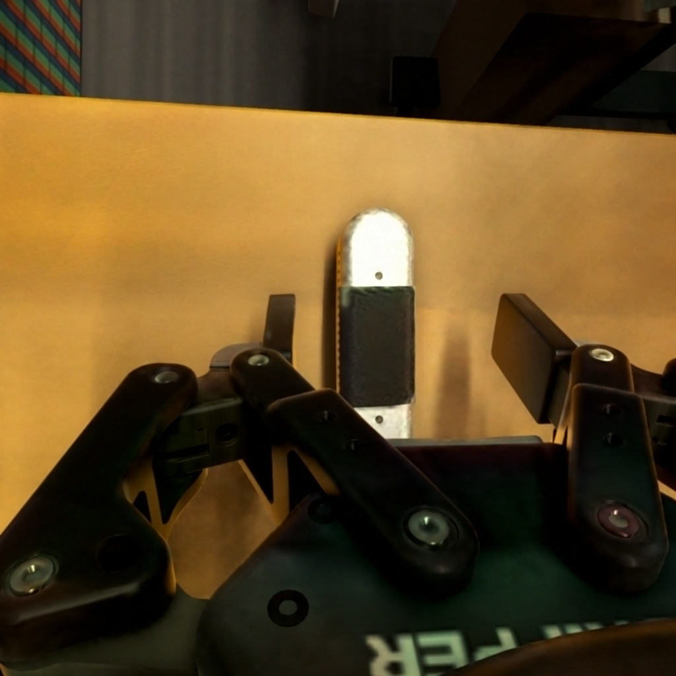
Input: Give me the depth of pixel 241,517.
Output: 192 mm
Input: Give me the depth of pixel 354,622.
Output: 65 mm
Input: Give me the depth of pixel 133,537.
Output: 73 mm
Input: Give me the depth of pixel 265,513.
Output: 192 mm
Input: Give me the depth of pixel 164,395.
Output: 102 mm
